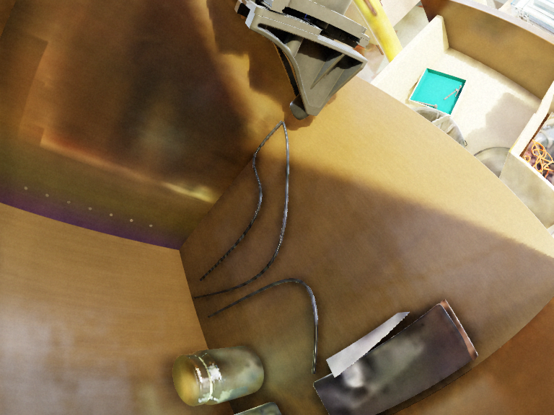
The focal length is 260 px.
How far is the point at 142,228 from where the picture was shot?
1.138 ft

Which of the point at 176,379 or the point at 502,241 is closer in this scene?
the point at 502,241

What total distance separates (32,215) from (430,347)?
1.468 feet

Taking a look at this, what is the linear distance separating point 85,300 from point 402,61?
0.506m

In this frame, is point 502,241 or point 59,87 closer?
point 502,241

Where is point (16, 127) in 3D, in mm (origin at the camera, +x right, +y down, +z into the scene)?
(-275, -84, 166)

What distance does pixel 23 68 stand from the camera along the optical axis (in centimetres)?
13.5

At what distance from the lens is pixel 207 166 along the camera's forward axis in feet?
1.072

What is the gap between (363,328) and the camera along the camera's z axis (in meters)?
0.195

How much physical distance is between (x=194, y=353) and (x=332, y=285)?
0.155 m

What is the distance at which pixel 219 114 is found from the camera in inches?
11.09

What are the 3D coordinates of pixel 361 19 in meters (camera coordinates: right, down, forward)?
(0.500, -1.123, 1.208)

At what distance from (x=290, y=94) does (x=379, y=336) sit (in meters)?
0.280

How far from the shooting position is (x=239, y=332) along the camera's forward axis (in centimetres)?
28.0

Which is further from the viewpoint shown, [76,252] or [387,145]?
[76,252]

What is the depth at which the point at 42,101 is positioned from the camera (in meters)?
0.169

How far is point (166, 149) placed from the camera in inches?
11.12
